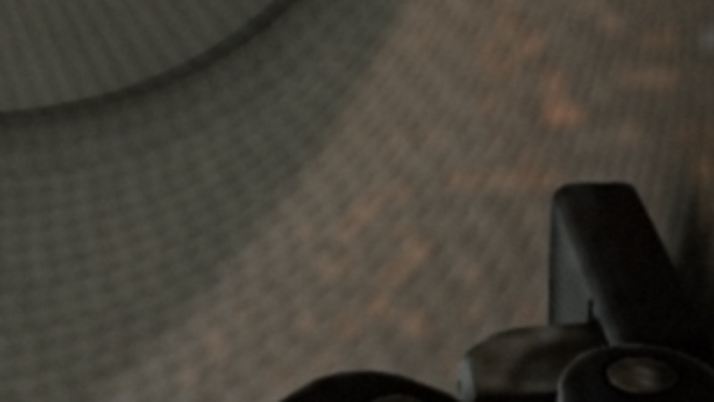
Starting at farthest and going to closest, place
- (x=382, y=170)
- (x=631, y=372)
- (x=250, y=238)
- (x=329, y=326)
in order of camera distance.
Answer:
(x=250, y=238)
(x=382, y=170)
(x=329, y=326)
(x=631, y=372)

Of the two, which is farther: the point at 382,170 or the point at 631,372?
the point at 382,170

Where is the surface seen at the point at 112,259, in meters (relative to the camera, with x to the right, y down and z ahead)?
(-0.059, 0.014, 0.425)

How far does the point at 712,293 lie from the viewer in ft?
0.480

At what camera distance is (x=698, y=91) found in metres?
0.157

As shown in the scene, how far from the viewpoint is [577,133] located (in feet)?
0.805

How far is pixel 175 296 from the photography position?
15.55 inches

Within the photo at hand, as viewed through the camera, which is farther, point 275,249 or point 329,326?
point 275,249

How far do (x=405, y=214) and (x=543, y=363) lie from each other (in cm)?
19.2

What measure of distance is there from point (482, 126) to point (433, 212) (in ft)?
0.058

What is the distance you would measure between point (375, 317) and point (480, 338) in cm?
5.7

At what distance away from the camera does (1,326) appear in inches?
16.38

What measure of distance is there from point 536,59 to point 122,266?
0.544 feet

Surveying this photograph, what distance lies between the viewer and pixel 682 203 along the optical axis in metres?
0.163

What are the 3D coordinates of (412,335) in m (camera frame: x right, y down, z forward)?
(0.009, 0.022, 0.290)

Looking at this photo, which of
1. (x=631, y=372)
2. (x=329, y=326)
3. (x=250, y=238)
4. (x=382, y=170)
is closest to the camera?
(x=631, y=372)

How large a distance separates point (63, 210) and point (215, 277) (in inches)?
3.13

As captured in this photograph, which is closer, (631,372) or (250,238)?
(631,372)

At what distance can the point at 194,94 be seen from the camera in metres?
0.470

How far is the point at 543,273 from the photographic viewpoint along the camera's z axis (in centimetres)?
23.8

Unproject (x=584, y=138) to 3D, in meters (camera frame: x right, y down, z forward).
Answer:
(0.031, -0.009, 0.237)

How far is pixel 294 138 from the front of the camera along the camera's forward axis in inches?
16.57

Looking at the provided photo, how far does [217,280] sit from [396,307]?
9.4cm
